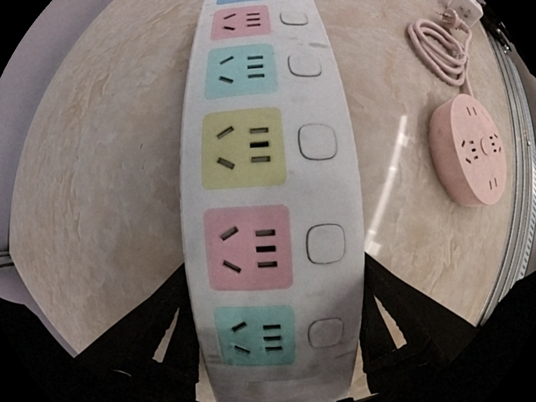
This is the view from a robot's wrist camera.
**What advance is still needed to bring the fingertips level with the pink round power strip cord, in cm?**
Around 11.9 cm to go.

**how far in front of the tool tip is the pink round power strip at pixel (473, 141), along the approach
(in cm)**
4.1 cm in the pointing direction.

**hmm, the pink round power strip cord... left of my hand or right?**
Right, no doubt.

